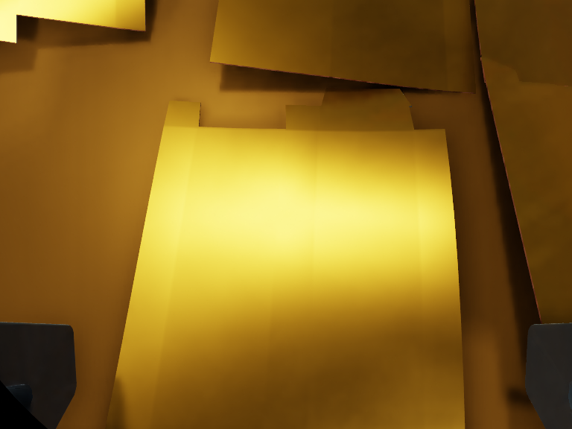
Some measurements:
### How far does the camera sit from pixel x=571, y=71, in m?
around 0.133 meters

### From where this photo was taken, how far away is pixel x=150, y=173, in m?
around 0.131 meters

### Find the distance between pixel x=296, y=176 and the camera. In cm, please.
around 12.5 centimeters

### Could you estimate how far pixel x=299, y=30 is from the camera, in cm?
around 14.0 centimeters

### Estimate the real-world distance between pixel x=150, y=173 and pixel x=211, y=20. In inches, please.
around 2.3 inches

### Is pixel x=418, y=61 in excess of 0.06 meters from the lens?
yes

